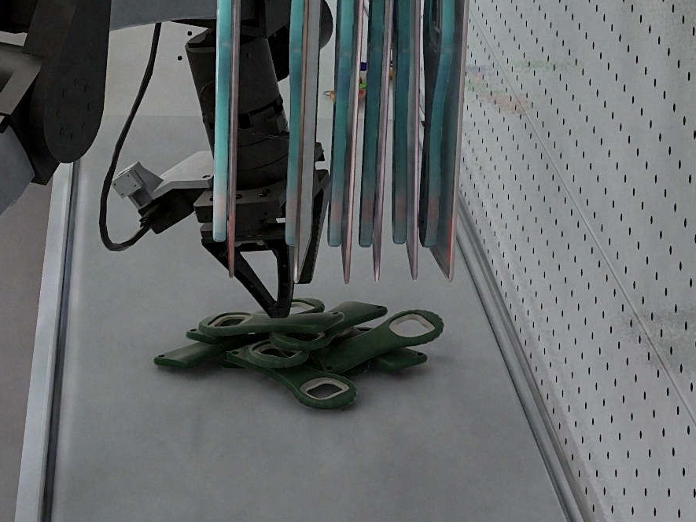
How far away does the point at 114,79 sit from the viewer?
228.4 cm

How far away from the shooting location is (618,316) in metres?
1.32

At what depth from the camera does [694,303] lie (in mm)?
1133

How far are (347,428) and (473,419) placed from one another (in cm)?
9.3

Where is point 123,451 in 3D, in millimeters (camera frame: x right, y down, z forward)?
(-150, 128, 1438)

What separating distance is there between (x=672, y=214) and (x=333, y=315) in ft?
1.42

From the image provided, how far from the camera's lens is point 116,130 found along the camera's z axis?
2.09m

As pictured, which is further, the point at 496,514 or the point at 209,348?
the point at 209,348

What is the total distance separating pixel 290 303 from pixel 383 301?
187 mm

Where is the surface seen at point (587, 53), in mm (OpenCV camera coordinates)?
(159, -138, 1421)

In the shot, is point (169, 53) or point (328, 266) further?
point (169, 53)

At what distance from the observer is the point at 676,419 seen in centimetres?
116.9

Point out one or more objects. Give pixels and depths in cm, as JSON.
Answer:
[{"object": "packaged bottle opener", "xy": [226, 20], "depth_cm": 100.3}, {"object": "green bottle opener", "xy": [306, 321], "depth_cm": 156.0}]

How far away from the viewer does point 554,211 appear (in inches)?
60.17

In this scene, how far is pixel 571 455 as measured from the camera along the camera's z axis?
1455 millimetres

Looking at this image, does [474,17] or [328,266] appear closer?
[328,266]

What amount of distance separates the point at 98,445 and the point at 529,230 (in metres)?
0.39

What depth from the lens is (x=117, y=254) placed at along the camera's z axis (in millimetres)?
1781
